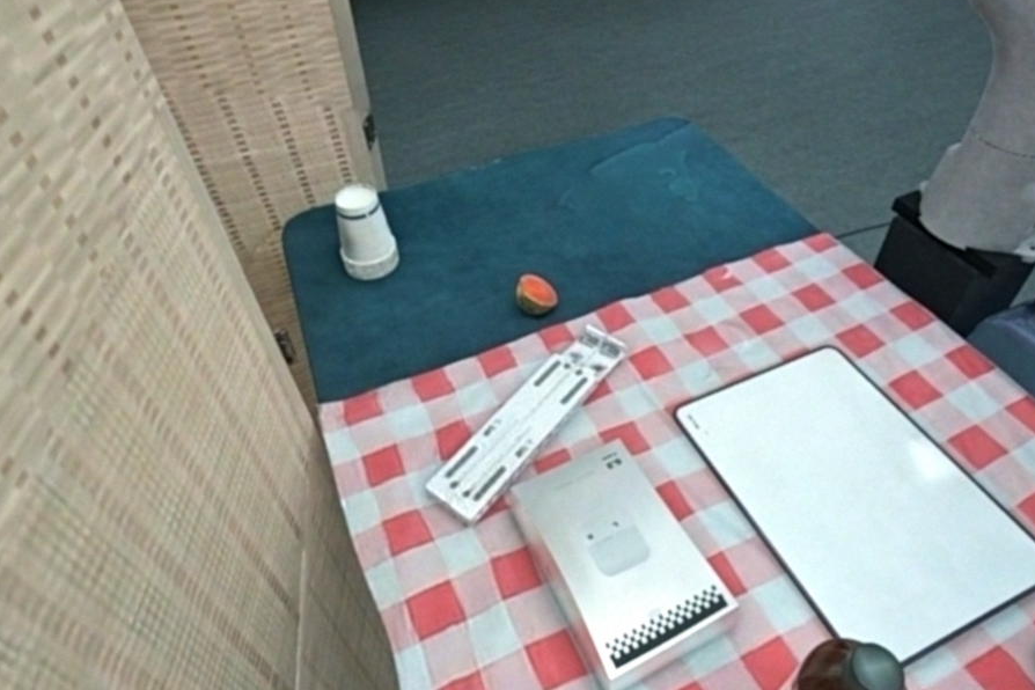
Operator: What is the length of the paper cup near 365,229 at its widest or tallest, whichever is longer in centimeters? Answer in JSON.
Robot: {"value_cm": 10.7}
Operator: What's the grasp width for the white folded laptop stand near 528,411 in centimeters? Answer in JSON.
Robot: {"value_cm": 6.3}
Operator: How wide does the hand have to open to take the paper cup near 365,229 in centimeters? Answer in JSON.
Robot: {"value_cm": 6.1}
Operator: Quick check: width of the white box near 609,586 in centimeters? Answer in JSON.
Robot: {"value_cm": 12.7}
